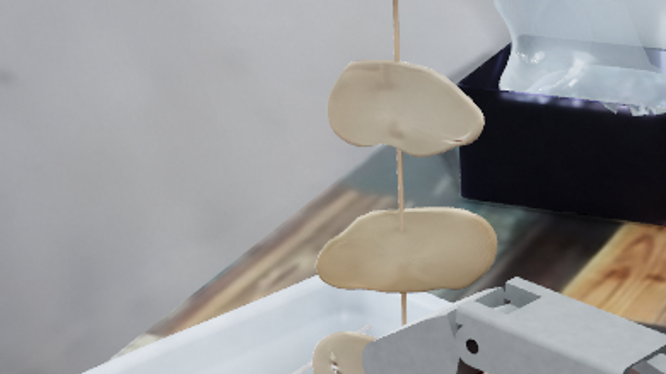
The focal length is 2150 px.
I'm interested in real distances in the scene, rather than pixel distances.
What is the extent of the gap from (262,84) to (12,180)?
0.291 metres

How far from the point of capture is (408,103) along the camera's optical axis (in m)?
0.809

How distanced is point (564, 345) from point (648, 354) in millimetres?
29

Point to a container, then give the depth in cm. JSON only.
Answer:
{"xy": [549, 96], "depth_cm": 149.9}

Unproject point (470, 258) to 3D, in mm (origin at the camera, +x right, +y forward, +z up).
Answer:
(53, 832, -28)

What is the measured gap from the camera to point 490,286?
1.428 m

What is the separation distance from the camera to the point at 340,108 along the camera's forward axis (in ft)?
2.716

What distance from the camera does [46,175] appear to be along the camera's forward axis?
6.267 ft

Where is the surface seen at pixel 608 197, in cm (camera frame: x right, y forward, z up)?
(19.4, 150.8, -0.7)

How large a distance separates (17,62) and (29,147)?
80 mm

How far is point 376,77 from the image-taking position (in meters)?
0.812

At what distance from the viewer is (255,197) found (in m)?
1.812

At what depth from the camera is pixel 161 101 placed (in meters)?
1.821

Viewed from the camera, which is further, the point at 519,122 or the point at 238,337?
the point at 519,122

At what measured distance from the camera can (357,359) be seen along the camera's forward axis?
0.853 m

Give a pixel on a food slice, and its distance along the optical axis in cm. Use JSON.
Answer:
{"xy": [386, 98], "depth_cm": 81.3}

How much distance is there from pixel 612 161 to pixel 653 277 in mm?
107
